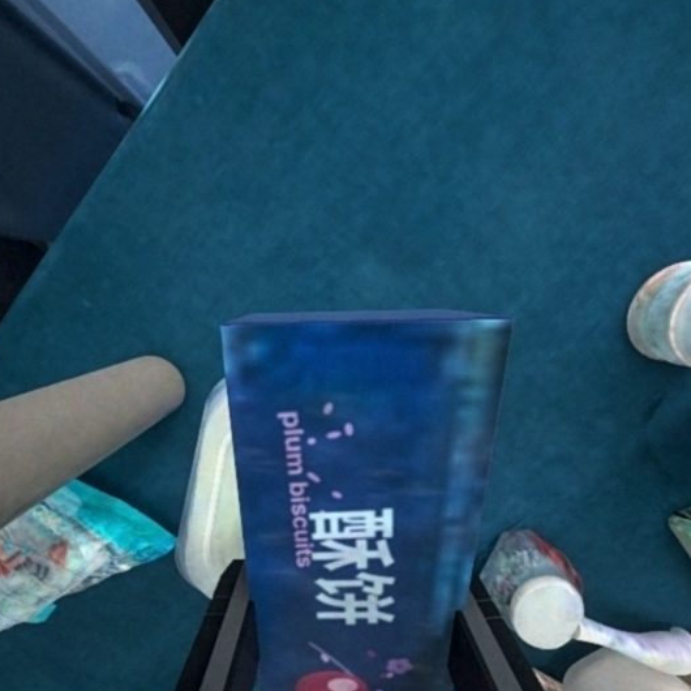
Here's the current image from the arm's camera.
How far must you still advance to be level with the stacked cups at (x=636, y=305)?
12.5 centimeters
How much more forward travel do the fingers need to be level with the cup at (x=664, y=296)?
11.2 centimeters
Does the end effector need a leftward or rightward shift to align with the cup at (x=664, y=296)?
right
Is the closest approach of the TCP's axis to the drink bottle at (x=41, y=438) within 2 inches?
no
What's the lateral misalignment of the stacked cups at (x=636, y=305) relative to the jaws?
right: 21.9 centimeters
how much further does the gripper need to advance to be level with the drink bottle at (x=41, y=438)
3.6 centimeters
